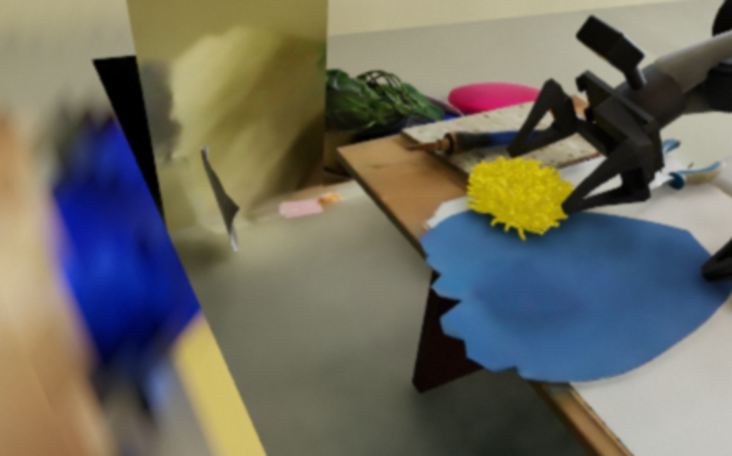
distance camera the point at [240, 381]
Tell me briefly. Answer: Approximately 77cm.
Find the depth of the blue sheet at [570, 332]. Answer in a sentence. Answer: The camera is 44cm from the blue sheet at [570, 332].
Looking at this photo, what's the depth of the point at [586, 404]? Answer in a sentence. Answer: The point at [586, 404] sits about 40cm away.
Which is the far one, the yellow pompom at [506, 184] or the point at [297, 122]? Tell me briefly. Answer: Farther: the point at [297, 122]
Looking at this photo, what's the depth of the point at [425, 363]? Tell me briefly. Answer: 73cm.
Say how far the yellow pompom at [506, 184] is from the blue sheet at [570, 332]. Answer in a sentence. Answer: I get 15cm.
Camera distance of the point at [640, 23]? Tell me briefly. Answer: Maybe 195cm.
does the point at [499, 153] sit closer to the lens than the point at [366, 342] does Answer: Yep.
